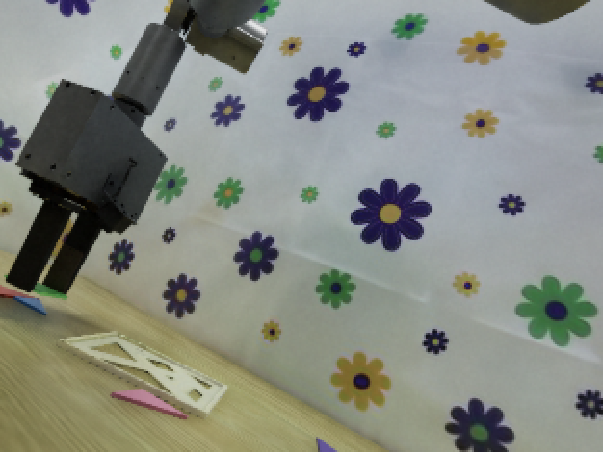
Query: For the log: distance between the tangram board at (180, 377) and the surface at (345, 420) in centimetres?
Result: 24.9
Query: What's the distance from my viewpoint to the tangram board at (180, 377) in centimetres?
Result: 43.9
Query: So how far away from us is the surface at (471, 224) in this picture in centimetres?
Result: 61.0
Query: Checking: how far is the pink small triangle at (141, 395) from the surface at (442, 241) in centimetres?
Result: 40.9
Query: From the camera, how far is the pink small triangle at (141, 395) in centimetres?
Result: 33.4
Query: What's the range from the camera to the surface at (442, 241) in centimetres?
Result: 61.4
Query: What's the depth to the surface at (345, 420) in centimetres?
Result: 60.4
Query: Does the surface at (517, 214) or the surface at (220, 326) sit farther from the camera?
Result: surface at (220, 326)
